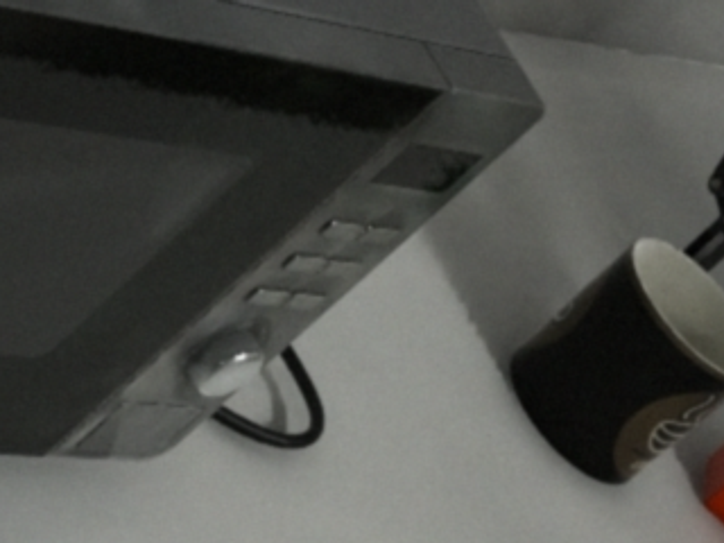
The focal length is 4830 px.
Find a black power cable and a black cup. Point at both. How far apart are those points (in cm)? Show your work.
Black power cable: at (245, 426), depth: about 214.8 cm
Black cup: at (609, 356), depth: about 236.1 cm
Difference across the image: about 18.3 cm
Depth difference = 236.1 - 214.8 = 21.3 cm
Distance = sqrt(difference across the image^2 + depth difference^2) = sqrt(18.3^2 + 21.3^2) = 28.1 cm
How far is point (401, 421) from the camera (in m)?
2.28
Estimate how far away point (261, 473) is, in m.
2.15
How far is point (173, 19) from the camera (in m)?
1.73
